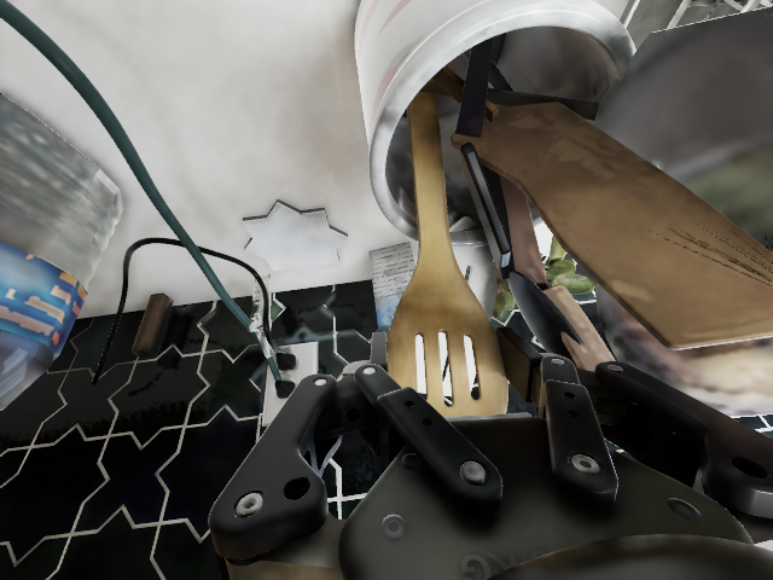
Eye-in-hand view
Measured from the fingertips, the black utensil at pixel 472,160 is 4.0 inches away.
To aim the arm at the white star tile at pixel 315,242, jog it 4.9 inches left and 1.0 inches up.
Moving straight along its axis, the tool tip reaches the level of the white star tile at pixel 315,242 after 11.1 inches.
